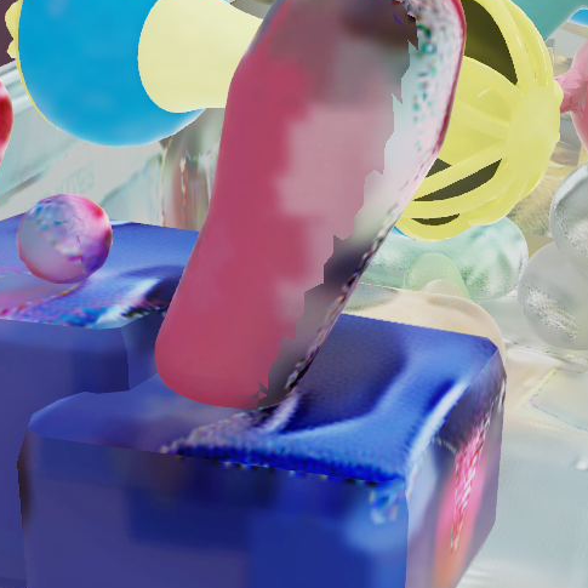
Compute the depth of the spot at pixel [251, 97] in camera coordinates. Give it in cm. Reply in plain English.
The spot at pixel [251, 97] is at a depth of 22cm.
Compute the depth of the spot at pixel [250, 233] in camera coordinates. Give it in cm. Reply in plain English.
The spot at pixel [250, 233] is at a depth of 23cm.
Compute the depth of the spot at pixel [161, 547] in camera coordinates. Give it in cm. Reply in plain English.
The spot at pixel [161, 547] is at a depth of 23cm.
Compute the depth of the spot at pixel [364, 125] in camera coordinates. Give it in cm. Reply in plain English.
The spot at pixel [364, 125] is at a depth of 22cm.
Compute the depth of the spot at pixel [261, 334] in camera coordinates. Give it in cm. Reply in plain English.
The spot at pixel [261, 334] is at a depth of 23cm.
Compute the depth of the spot at pixel [192, 107] in camera coordinates. Give it in cm. Reply in plain English.
The spot at pixel [192, 107] is at a depth of 45cm.
Now find how far the spot at pixel [192, 107] is from the spot at pixel [364, 125]. Give it in cm. Reply in plain English.
The actual distance between the spot at pixel [364, 125] and the spot at pixel [192, 107] is close to 24cm.
